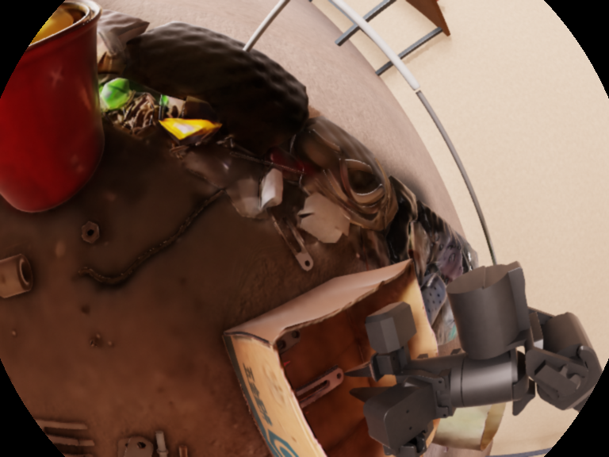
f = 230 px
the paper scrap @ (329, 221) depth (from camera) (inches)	13
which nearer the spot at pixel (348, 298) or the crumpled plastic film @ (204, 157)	spot at pixel (348, 298)
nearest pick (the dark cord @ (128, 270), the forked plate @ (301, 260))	dark cord
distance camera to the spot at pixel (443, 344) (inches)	23
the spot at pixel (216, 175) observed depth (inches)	11
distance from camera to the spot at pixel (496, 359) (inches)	5
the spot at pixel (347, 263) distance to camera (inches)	16
